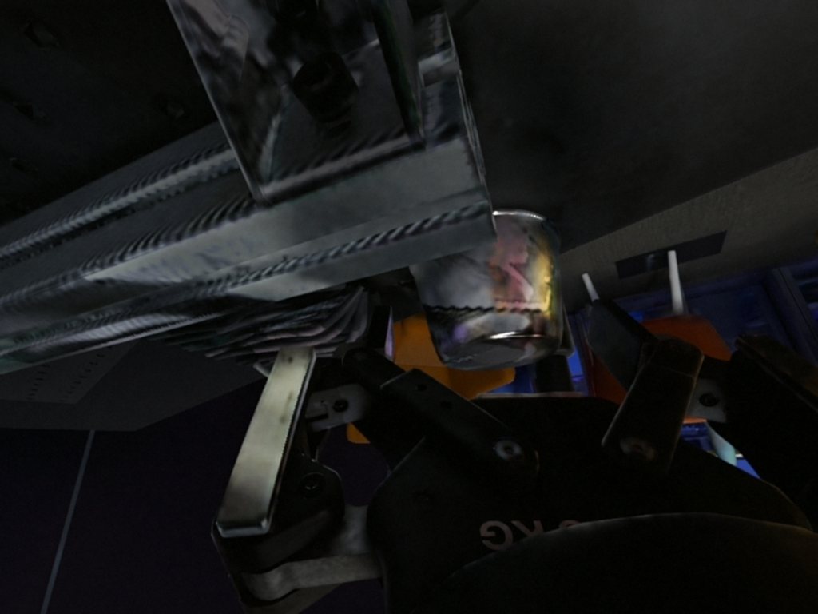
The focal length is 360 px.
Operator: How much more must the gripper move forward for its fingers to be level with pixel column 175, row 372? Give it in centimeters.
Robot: Something like 13.9 cm.
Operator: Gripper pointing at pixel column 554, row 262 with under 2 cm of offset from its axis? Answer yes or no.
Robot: no
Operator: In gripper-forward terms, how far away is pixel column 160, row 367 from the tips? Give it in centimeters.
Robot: Roughly 12.7 cm ahead of the tips.
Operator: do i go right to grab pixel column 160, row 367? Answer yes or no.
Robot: no
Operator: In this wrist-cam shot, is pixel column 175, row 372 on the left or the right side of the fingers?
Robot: Pretty sure it's left.
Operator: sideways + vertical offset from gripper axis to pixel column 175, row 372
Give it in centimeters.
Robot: Shift 27.3 cm left and 14.1 cm down.
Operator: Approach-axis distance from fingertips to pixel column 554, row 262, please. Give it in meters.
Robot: Roughly 0.005 m ahead of the tips.
